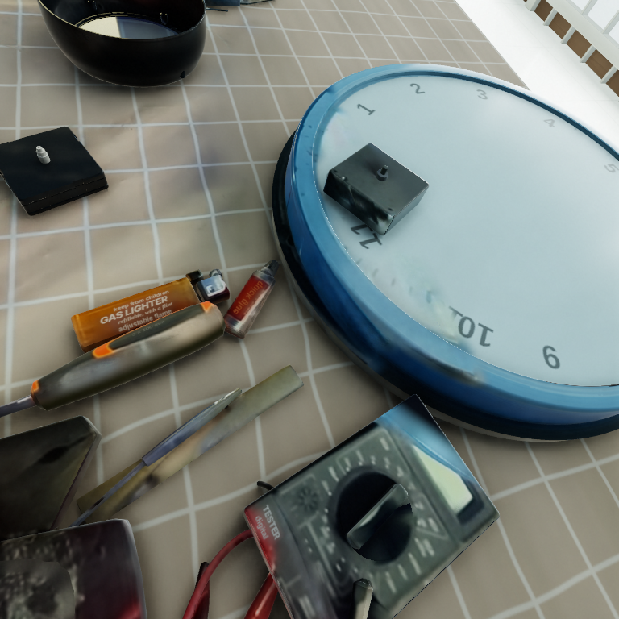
- the point at x=593, y=322 to the black square clock movement at pixel x=69, y=171 straight line: 0.372 m
- the black multimeter at pixel x=376, y=499 z distance from camera: 0.190 m
- the point at x=429, y=147 depth from viewpoint: 0.310 m
- the screwdriver at pixel x=164, y=334 to the black multimeter at pixel x=376, y=499 dist: 0.141 m
- camera depth of the point at x=227, y=555: 0.190 m
- range to the black square clock movement at pixel x=69, y=171: 0.264 m
